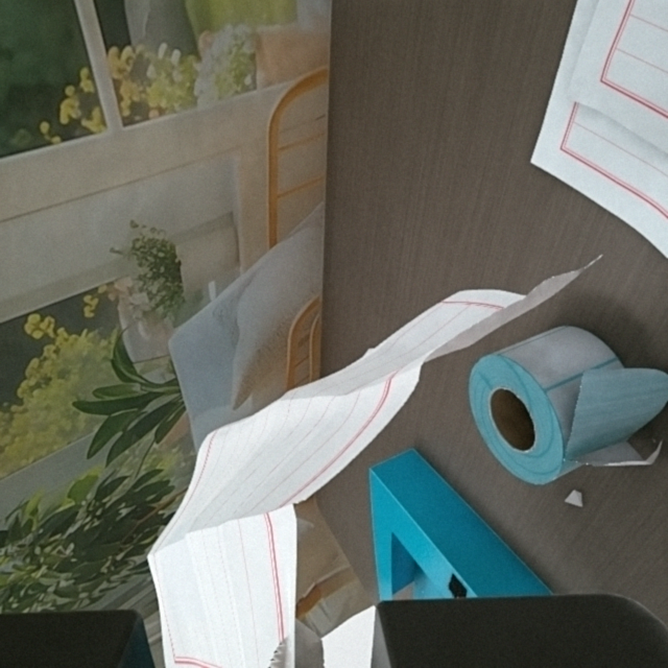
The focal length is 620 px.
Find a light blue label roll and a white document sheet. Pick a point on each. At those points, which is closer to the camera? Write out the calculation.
Light blue label roll: at (555, 372), depth: about 36.9 cm
White document sheet: at (251, 599), depth: about 17.1 cm
Compare the depths: 17.1 < 36.9
Closer: white document sheet
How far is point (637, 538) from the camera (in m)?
0.417
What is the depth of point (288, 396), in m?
0.257
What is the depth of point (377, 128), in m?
0.549
